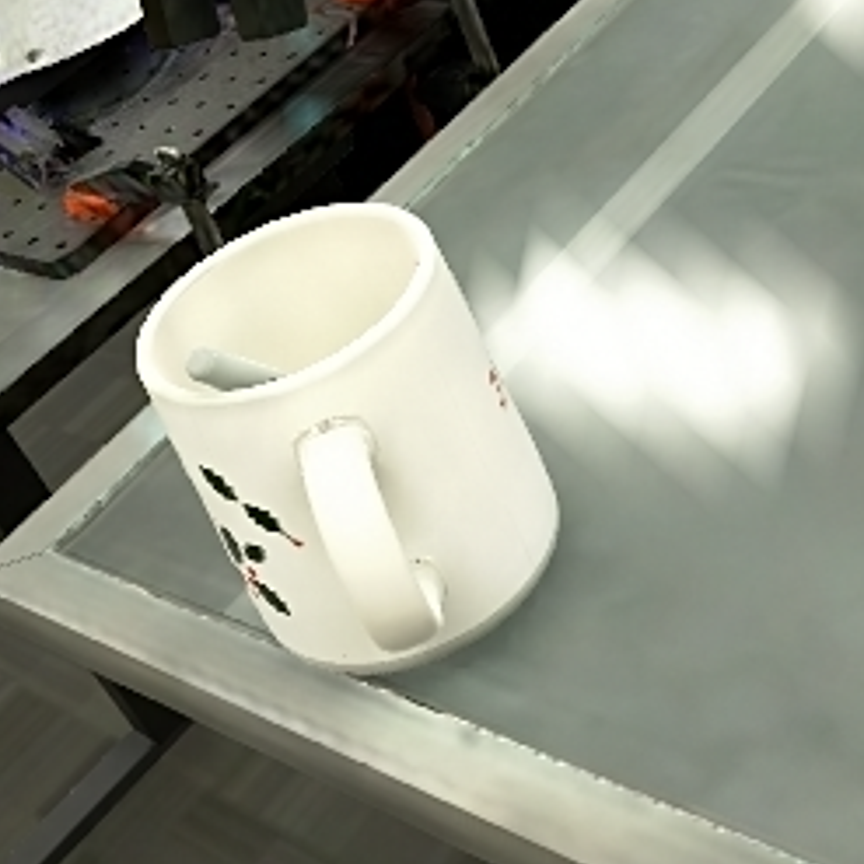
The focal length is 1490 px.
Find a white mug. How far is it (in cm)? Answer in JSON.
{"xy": [393, 425], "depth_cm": 38.5}
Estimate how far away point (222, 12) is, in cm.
90.7
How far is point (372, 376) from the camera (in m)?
0.377
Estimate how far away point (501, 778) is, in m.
0.397
